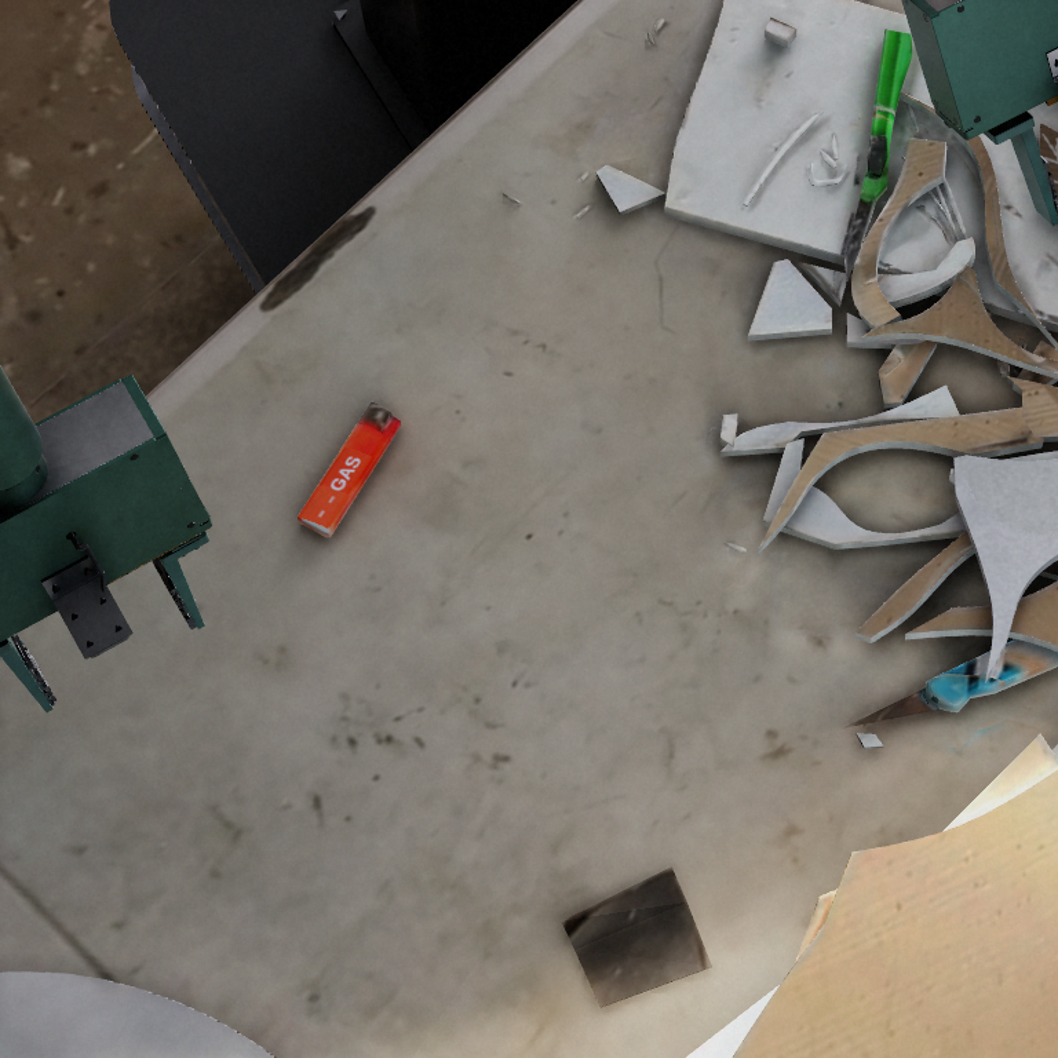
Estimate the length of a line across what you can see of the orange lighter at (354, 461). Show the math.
Actual size ≈ 8.8 cm
Opposite edges: (311, 530), (388, 410)
Size in the image = √((388 - 311)² + (530 - 410)²) = 143 px
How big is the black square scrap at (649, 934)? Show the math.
Actual size ≈ 7.0 cm
Opposite edges: (581, 964), (692, 916)
Size in the image = √((692 - 581)² + (964 - 916)²) = 121 px
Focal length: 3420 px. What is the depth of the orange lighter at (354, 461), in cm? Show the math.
Depth = focal length · actual size / size in the image = 3420 · 8.8 / 143 = 210.5 cm
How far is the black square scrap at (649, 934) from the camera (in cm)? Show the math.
Depth = focal length · actual size / size in the image = 3420 · 7.0 / 121 = 197.9 cm
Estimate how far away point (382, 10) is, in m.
2.464
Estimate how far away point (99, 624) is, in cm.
170.9
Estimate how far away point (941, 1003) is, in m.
1.908
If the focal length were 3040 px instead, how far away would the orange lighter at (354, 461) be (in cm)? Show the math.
Depth = focal length · actual size / size in the image = 3040 · 8.8 / 143 = 187.1 cm
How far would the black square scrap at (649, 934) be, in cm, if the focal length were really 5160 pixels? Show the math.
Depth = focal length · actual size / size in the image = 5160 · 7.0 / 121 = 298.5 cm
